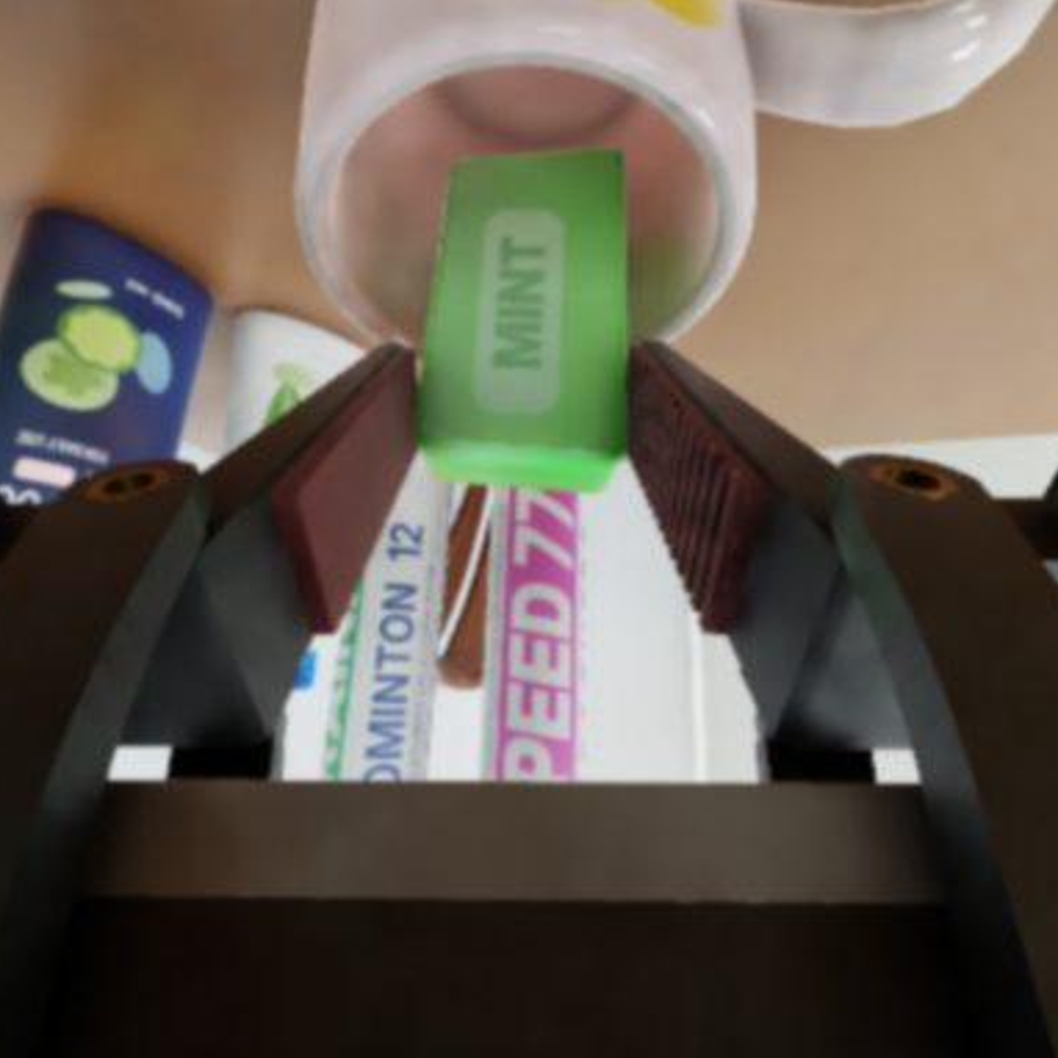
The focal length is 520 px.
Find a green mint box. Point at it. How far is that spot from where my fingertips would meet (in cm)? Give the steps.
Where the fingertips would meet: at (520, 392), depth ≈ 12.0 cm
Green mint box: at (547, 270), depth ≈ 12.3 cm
Ahead = object depth − fingertip depth = 12.3 − 12.0 = 0.3 cm
Right of the fingertips ≈ 0.6 cm
Down from the fingertips ≈ -3.0 cm
Straight-line distance = √(ahead² + right² + down²) = √(0.3² + 0.6² + (-3.0)²) = 3.1 cm
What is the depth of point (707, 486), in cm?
6.4
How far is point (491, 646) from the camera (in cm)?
34.0
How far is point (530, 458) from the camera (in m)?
0.11
